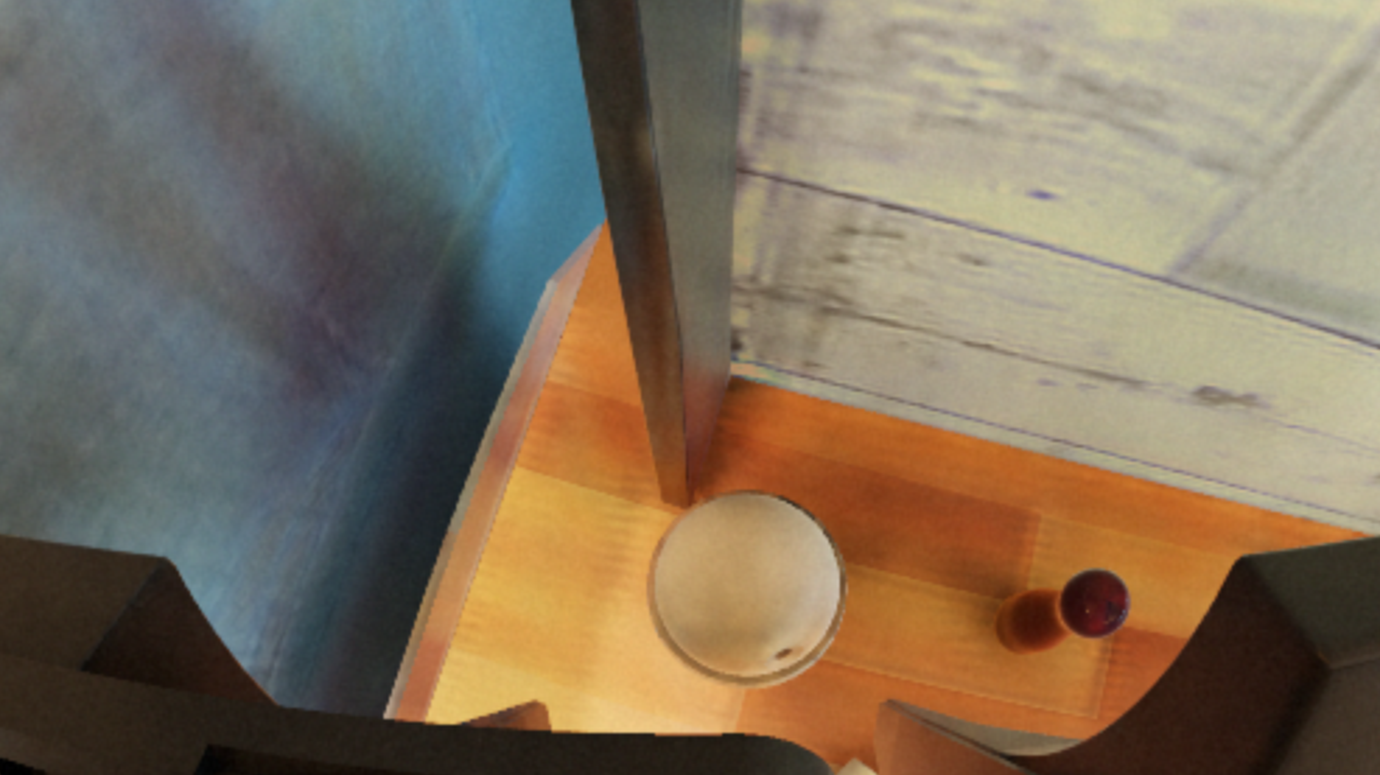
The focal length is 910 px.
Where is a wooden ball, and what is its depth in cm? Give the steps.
Pixel: (773, 594)
Edge pixels: (655, 586), (839, 586)
Apparent size = 839 - 655 = 184 px
Actual size ~ 4.1 cm
Distance from the camera = focal length * actual size / apparent size = 910 * 4.1 / 184 = 20.3 cm
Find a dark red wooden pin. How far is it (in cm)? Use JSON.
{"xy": [1090, 611], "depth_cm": 19.2}
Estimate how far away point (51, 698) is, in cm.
3.4
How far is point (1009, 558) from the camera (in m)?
0.267
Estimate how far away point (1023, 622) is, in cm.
22.9
